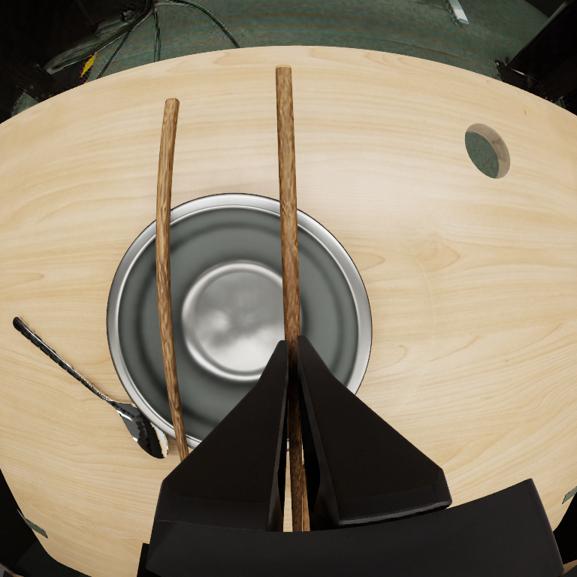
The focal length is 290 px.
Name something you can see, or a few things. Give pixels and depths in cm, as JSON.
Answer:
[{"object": "metal spoon", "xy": [159, 445], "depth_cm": 17.9}, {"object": "brown wooden chopstick", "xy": [169, 343], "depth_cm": 13.0}]

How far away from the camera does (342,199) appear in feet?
0.613

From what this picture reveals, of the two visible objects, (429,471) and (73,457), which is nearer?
(429,471)

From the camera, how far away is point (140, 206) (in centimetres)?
18.5

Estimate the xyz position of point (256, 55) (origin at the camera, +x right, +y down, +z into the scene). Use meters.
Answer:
(-0.025, -0.184, 0.180)

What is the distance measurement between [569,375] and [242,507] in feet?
1.119

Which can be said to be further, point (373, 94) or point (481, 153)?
point (481, 153)

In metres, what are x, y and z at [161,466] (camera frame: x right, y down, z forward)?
(-0.103, 0.145, 0.194)

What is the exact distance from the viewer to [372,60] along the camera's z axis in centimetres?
18.1

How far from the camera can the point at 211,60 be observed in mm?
180

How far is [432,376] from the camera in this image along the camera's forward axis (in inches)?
7.60

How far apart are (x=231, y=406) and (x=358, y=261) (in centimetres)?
12.2

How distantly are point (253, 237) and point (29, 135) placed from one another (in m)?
0.263

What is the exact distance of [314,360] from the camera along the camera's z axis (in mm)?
85

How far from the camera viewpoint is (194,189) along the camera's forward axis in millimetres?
185

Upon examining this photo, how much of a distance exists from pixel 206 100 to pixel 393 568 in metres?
0.250

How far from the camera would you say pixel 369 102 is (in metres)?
0.183

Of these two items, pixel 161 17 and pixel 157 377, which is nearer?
pixel 157 377
